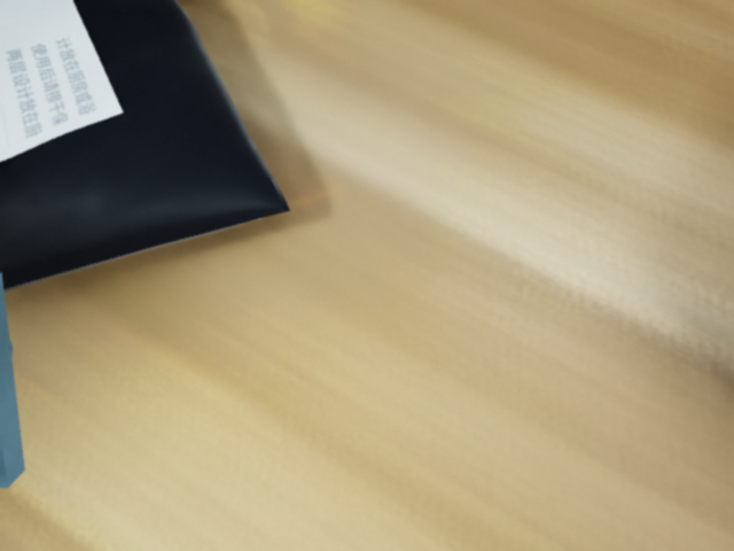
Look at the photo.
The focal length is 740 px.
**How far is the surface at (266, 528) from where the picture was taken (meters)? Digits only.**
0.252

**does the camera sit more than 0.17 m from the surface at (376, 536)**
Yes.

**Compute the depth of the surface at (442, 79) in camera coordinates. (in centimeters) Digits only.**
33.2

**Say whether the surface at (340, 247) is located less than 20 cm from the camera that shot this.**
No.

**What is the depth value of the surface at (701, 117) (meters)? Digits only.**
0.319

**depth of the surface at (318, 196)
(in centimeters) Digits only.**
30.8

